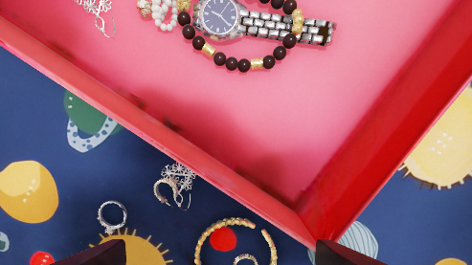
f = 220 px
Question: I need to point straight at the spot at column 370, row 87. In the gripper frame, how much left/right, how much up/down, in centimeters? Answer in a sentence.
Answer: Move 9.4 centimeters right and 7.1 centimeters up.

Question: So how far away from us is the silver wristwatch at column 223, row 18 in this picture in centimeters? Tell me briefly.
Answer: About 12.8 centimeters from the camera.

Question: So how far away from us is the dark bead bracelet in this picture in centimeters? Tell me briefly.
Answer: About 13.2 centimeters from the camera.

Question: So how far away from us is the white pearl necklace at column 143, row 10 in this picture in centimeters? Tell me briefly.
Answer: About 12.9 centimeters from the camera.

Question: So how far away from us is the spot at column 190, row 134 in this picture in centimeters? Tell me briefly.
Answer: About 14.8 centimeters from the camera.

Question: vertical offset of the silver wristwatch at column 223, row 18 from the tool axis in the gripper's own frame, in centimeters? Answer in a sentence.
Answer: Shift 10.8 centimeters up.

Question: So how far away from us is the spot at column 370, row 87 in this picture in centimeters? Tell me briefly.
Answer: About 14.1 centimeters from the camera.

